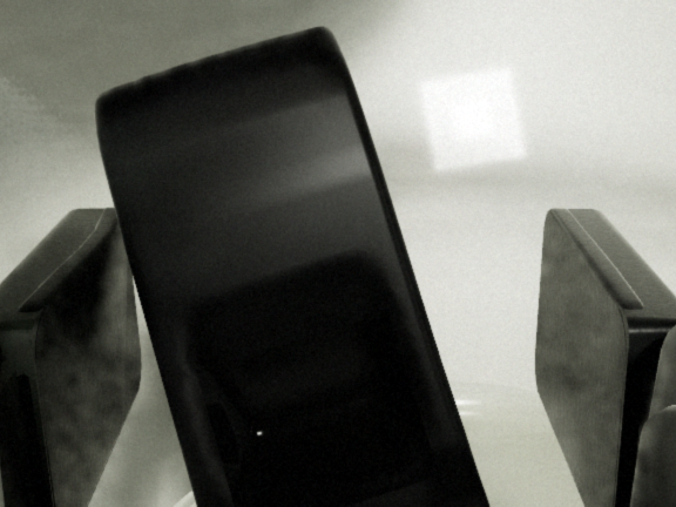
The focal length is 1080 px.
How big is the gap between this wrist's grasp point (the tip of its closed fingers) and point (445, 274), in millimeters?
81

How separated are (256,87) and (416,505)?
43 millimetres

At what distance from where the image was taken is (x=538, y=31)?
208 mm

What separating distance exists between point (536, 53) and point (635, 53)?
0.063ft

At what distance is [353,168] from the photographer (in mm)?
103

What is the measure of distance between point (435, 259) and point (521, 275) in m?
0.02

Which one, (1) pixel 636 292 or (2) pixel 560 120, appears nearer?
(1) pixel 636 292

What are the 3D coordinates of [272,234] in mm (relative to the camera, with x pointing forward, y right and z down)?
(103, -6, -2)

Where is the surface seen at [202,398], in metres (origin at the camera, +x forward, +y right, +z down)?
(0.103, -0.013, 0.014)

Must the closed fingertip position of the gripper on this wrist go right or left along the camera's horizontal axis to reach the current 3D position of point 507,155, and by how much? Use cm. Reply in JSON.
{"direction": "right", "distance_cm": 3.3}

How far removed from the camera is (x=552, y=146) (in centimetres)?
20.6

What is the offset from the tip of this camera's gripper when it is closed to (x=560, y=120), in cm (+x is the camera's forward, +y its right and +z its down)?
(8.1, 4.3, -2.9)

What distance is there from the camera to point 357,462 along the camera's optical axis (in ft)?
0.34

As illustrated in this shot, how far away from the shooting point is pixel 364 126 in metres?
0.10

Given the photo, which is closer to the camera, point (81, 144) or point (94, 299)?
point (94, 299)

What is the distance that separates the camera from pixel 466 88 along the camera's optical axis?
0.21 meters

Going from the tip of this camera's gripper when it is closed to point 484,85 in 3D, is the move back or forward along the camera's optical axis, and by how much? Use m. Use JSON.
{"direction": "forward", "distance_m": 0.082}

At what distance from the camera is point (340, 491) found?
0.336 ft

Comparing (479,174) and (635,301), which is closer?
(635,301)

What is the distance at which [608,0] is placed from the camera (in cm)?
20.8

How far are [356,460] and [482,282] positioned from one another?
4.08 inches

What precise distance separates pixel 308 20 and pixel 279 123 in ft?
0.36

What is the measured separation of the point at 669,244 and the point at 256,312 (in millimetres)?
123

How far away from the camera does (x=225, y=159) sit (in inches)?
4.09

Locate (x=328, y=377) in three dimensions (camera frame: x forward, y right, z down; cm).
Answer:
(10.8, -0.1, 1.2)
